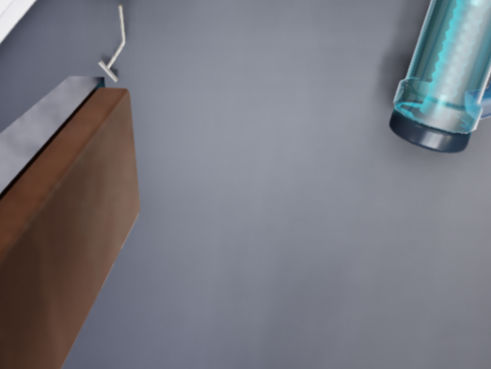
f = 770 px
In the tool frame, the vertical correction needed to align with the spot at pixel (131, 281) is 49 mm down.
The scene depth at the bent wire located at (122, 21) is 127 mm.
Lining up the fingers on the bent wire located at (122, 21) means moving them 36 mm left and 4 mm up.
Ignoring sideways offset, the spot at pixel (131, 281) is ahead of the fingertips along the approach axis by 50 mm.
